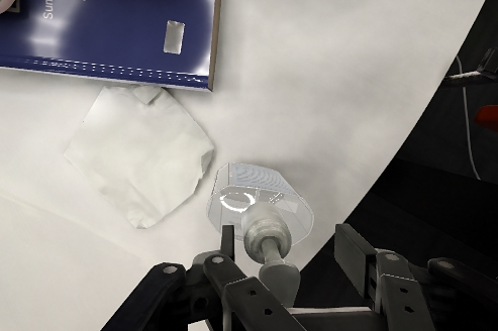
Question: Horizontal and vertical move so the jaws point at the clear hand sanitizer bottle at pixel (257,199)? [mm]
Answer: left 14 mm, up 17 mm

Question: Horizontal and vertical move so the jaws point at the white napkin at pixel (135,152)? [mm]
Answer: left 129 mm, up 33 mm

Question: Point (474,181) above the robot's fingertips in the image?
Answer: yes

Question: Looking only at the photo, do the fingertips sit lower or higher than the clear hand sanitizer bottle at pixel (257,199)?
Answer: lower

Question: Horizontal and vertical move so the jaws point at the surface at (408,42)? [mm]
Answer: right 146 mm, up 143 mm

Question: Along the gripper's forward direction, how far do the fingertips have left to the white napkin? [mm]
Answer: approximately 125 mm

